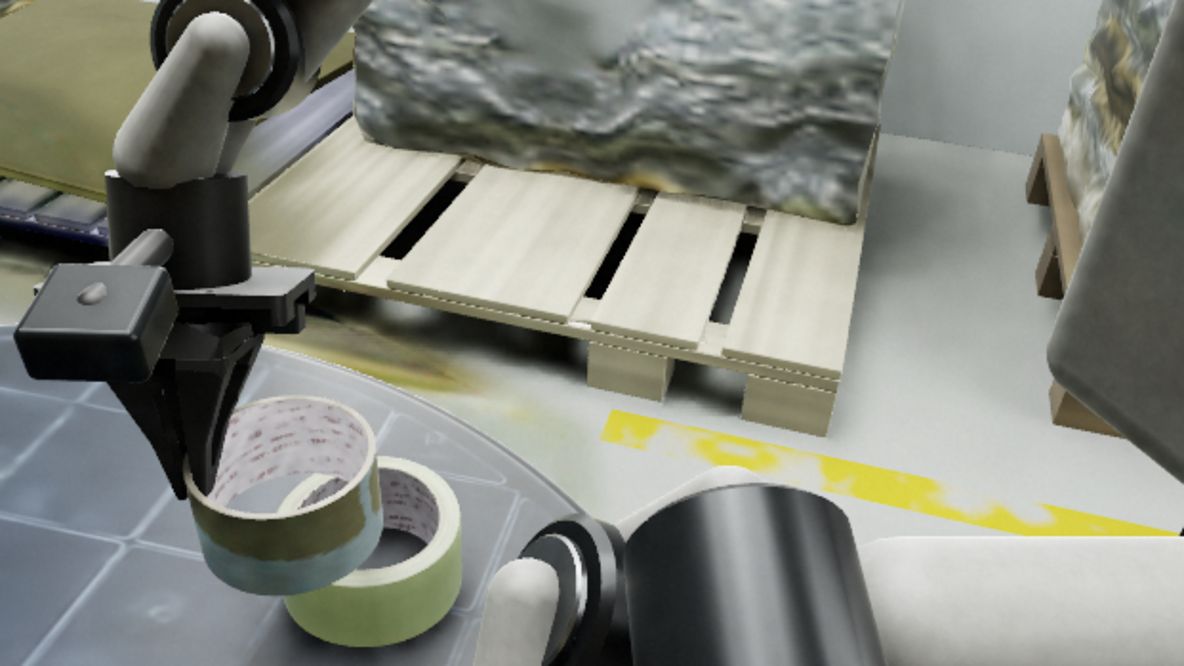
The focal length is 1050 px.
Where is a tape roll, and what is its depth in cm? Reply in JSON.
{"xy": [325, 541], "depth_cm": 46.2}
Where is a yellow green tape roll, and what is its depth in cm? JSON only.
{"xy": [363, 621], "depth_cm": 53.2}
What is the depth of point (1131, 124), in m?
0.421
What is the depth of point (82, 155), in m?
2.159
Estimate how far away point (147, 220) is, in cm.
42.1
